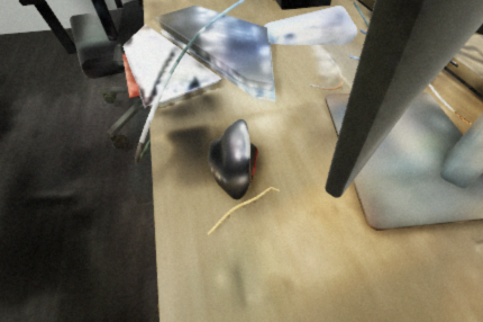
> Determine whether the computer mouse at <227, 172> is narrower than 3 centimetres. Write 1 for yes and 0 for no.
0
> camera to the computer mouse at <227, 172> distance pls
A rough figure will do.
32 centimetres
